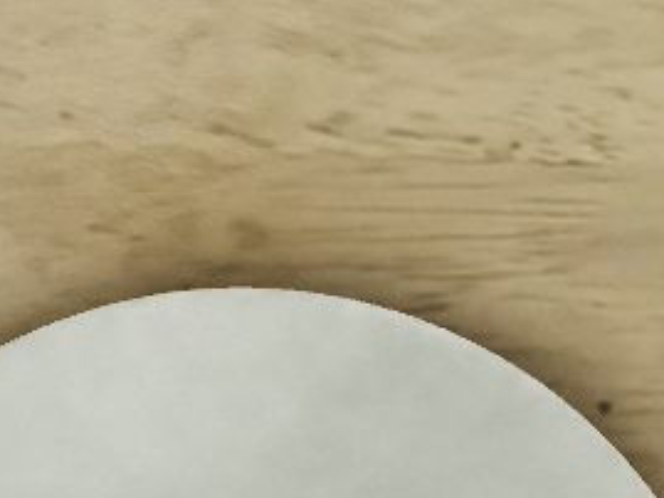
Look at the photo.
<question>In this picture, how far from the camera is the point at (85, 279)? (in mm) Format: JSON</question>
<answer>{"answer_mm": 295}</answer>
<question>Checking: how far is the point at (443, 203) from my camera right now? (in mm) Format: JSON</question>
<answer>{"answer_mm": 298}</answer>
<question>please estimate depth for the point at (388, 141)
(in mm) Format: JSON</question>
<answer>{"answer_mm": 296}</answer>
